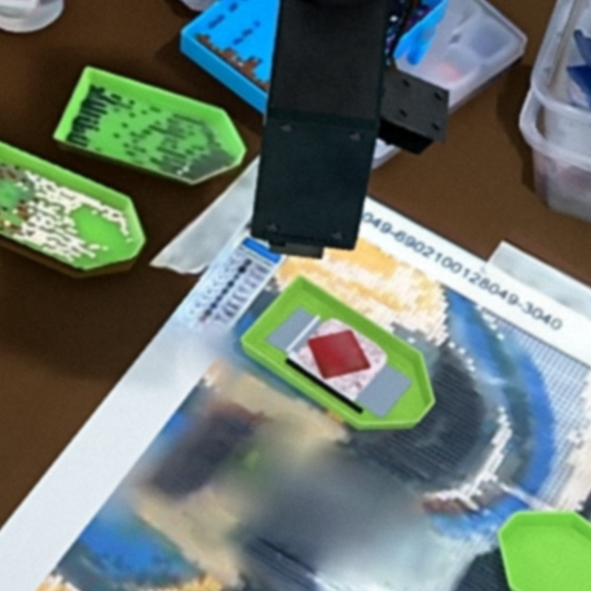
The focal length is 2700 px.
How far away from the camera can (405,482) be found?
1237mm

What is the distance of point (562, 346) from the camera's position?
50.52 inches

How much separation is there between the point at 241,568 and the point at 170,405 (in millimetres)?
90

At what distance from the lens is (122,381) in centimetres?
125.4

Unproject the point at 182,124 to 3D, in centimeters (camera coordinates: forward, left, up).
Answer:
(133.3, 5.6, 8.5)

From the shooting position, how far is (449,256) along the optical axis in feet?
4.284

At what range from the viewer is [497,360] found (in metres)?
1.276

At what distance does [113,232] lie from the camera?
4.249ft

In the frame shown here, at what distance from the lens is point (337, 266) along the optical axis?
4.258 feet

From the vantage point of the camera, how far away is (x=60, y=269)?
1282 millimetres

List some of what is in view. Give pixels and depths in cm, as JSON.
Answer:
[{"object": "empty green tray", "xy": [542, 545], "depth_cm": 122.2}]

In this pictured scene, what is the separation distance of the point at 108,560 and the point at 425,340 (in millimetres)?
190

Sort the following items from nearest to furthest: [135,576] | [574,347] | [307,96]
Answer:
[307,96] < [135,576] < [574,347]

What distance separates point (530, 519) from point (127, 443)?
0.613 ft

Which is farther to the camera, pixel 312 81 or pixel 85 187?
pixel 85 187

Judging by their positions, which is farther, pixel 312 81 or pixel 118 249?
pixel 118 249

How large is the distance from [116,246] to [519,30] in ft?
0.783

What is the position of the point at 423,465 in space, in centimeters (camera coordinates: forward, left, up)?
(124.2, -5.9, -7.8)
